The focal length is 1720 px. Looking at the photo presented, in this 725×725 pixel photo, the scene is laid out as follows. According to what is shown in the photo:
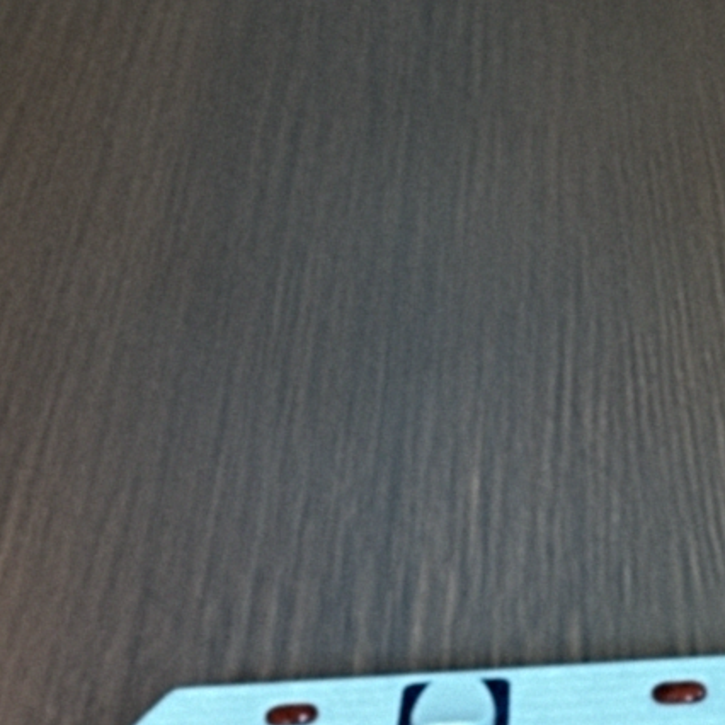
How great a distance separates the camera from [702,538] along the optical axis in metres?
0.279

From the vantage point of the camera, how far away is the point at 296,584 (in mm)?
286

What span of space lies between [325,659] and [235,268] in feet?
0.342

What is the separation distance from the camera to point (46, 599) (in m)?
0.292

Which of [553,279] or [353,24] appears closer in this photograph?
[553,279]

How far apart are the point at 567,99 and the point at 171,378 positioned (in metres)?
0.112

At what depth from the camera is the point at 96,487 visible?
0.310 m

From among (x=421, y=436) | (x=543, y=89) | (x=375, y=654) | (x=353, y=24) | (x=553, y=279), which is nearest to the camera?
(x=375, y=654)

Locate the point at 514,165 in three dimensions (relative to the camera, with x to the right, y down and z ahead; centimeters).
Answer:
(3.2, -4.1, 36.2)

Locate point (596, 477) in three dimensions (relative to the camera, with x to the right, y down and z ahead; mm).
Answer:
(40, 20, 293)

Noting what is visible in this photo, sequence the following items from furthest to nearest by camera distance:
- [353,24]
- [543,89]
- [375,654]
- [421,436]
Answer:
[353,24] > [543,89] > [421,436] > [375,654]

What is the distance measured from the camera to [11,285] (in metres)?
0.358

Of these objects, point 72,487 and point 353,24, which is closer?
point 72,487

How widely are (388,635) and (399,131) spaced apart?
0.458ft

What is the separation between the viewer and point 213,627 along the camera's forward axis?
28.1 centimetres

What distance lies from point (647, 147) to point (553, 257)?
0.040 meters

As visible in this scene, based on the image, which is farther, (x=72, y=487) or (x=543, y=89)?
(x=543, y=89)

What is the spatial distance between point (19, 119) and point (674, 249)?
0.159 meters

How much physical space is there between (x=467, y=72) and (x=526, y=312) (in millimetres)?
85

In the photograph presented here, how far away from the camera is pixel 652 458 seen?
0.294 meters

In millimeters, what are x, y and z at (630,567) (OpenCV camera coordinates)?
(44, 33, 277)

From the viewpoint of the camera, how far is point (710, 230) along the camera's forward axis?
1.106ft

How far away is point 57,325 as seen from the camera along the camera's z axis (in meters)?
0.346
